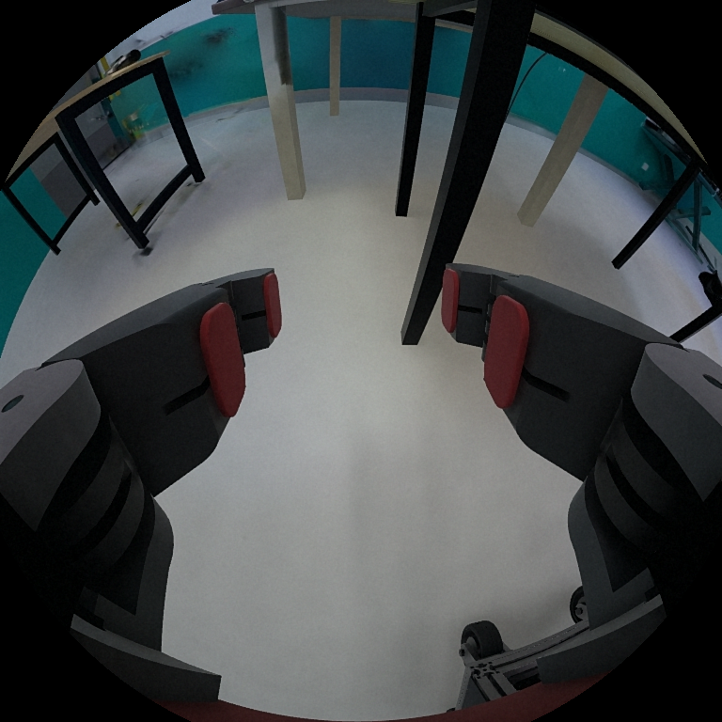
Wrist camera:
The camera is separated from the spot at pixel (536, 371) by 2.4 inches.
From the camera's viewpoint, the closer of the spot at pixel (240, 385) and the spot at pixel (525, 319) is the spot at pixel (525, 319).
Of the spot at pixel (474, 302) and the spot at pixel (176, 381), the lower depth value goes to the spot at pixel (176, 381).
